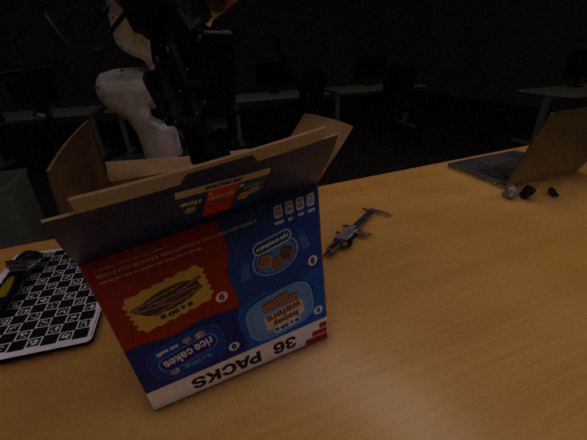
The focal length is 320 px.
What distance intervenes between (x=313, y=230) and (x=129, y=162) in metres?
0.279

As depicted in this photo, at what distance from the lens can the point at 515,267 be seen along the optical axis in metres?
0.589

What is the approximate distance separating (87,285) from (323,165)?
507 millimetres

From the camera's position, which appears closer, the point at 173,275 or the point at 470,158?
the point at 173,275

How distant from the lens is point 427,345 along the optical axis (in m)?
0.446

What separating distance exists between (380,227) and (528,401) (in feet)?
1.381

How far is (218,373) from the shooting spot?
39.6 centimetres

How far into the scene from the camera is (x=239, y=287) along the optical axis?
13.90 inches

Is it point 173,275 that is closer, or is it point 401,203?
point 173,275

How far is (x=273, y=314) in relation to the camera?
396 mm

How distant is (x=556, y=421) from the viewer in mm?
350

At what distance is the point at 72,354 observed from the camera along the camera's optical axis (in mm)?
458

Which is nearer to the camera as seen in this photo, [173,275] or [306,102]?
[173,275]

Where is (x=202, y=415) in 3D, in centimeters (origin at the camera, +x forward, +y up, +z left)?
(37.3, -22.5, 10.5)

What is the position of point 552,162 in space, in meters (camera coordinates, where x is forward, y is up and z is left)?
(0.894, 0.159, -0.717)

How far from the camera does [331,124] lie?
15.64 inches

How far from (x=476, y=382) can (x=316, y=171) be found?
0.324 meters
